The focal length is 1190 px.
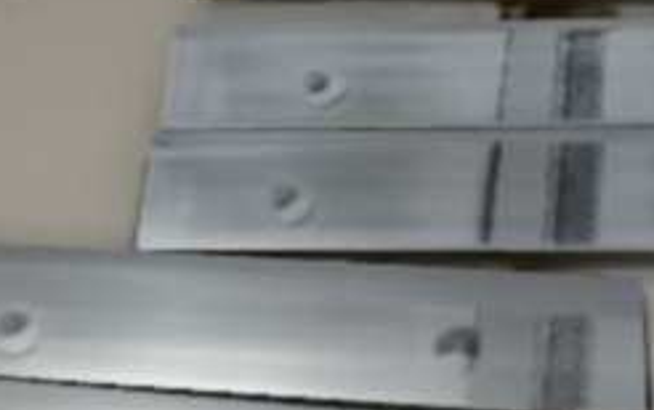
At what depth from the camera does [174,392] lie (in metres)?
0.261

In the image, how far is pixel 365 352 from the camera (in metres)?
0.258

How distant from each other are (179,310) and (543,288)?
81mm

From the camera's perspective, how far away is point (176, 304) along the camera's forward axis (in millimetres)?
268

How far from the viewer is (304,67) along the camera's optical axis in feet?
0.977

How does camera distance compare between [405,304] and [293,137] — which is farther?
[293,137]

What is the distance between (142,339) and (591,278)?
10.0 cm

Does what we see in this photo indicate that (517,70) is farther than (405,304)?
Yes

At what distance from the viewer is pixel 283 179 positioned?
0.282 m

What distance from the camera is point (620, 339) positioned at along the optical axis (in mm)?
255

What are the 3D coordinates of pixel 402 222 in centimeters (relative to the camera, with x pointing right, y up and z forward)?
(1.7, -0.4, 27.4)

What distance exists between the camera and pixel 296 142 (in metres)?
0.287

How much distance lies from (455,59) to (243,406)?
10.1 centimetres

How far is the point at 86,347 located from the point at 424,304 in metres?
0.075

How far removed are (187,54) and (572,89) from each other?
97mm

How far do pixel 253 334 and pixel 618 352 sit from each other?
7.8 centimetres

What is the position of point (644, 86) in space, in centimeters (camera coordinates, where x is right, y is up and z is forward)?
(7.7, 2.9, 28.6)

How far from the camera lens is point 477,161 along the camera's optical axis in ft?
0.919

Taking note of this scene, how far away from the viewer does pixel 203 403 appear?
256mm

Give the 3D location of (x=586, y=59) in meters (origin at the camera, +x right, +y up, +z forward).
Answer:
(0.064, 0.036, 0.292)
